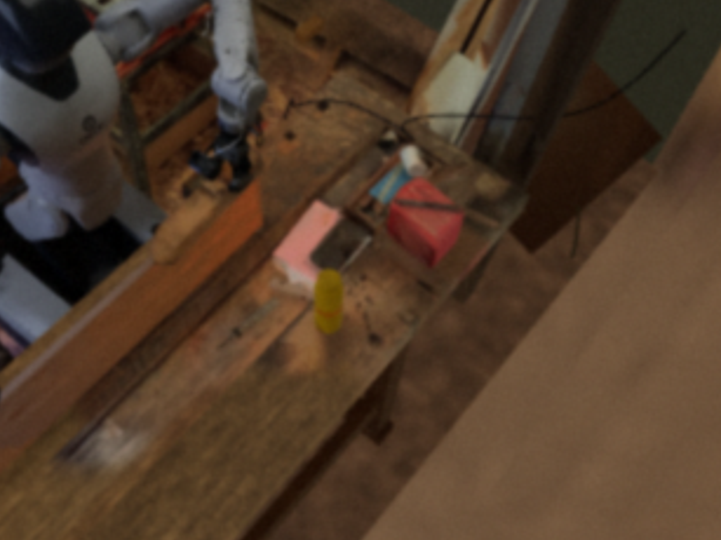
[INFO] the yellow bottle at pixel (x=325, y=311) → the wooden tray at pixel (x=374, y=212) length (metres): 0.4
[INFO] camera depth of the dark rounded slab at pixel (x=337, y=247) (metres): 2.3
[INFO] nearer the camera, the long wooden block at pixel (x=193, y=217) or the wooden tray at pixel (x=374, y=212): long wooden block
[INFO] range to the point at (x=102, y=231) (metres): 3.0
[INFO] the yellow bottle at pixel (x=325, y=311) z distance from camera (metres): 2.1
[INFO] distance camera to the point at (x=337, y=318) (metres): 2.1
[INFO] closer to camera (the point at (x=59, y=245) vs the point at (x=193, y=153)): point at (x=193, y=153)
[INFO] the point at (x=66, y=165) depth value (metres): 2.1
